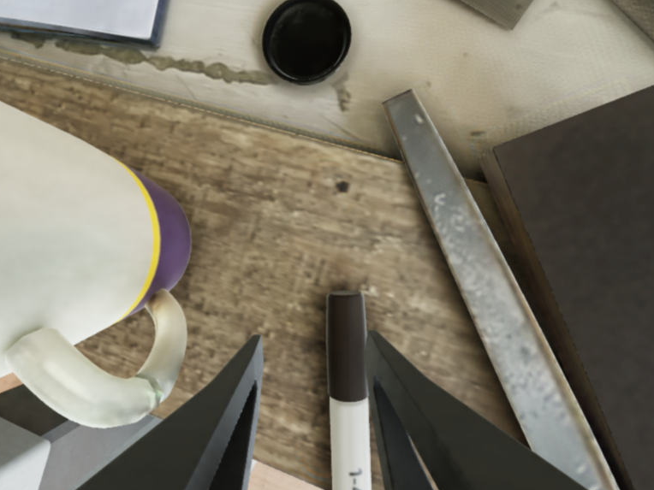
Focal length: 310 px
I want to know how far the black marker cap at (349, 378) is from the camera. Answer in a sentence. It's 12.7 cm away.
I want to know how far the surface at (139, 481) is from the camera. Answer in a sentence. It's 4.7 cm away.
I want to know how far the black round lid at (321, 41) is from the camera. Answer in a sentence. It's 16.3 cm away.
